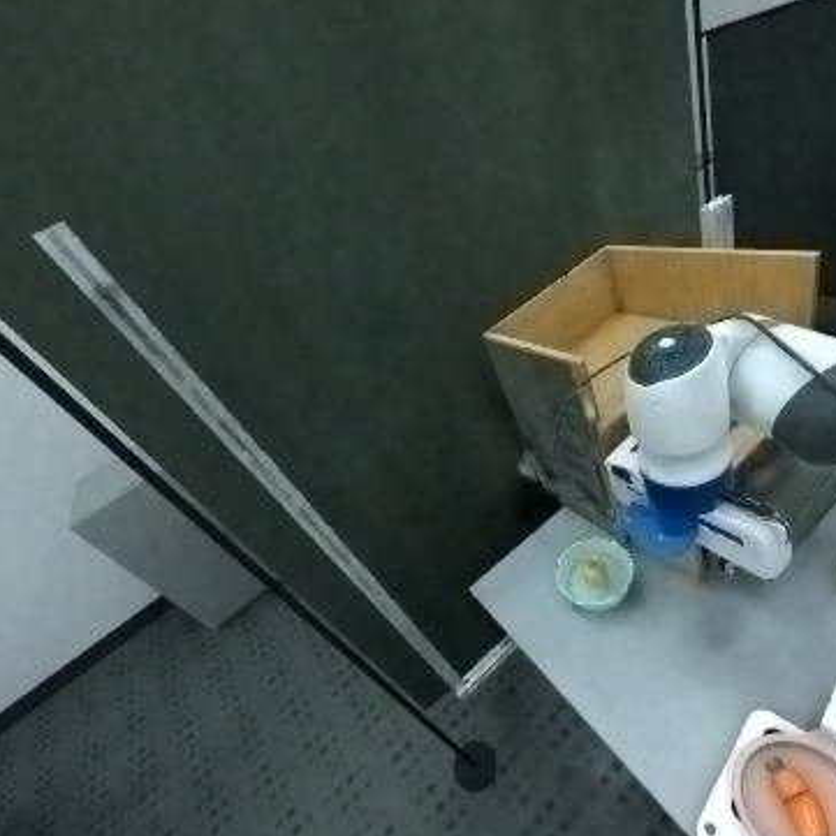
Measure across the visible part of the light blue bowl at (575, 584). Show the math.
Physical size ≈ 12.6 cm
Edge pixels: (556, 574), (631, 574)
Size in the image = 631 − 556 = 75 px
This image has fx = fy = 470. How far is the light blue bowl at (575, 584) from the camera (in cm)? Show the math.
Distance from the camera = focal length × physical size / size in the image = 470 × 12.6 / 75 = 79.0 cm
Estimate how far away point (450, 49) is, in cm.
70.9
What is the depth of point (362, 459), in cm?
87.8
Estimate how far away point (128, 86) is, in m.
0.538
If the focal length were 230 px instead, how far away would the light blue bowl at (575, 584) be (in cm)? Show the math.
Distance from the camera = focal length × physical size / size in the image = 230 × 12.6 / 75 = 38.6 cm
